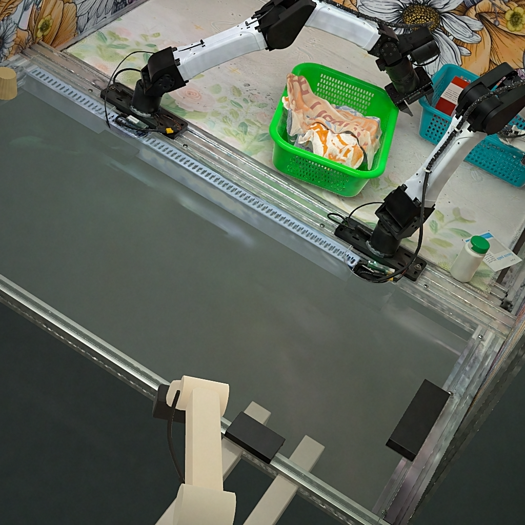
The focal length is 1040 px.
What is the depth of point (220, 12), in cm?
272.8
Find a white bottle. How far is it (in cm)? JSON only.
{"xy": [464, 259], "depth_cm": 216.9}
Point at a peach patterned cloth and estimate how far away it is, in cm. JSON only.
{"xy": [298, 99], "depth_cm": 237.5}
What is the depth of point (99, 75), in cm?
237.1
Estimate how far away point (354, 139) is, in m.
2.280
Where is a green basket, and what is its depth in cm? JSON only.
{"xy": [281, 148], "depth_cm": 224.4}
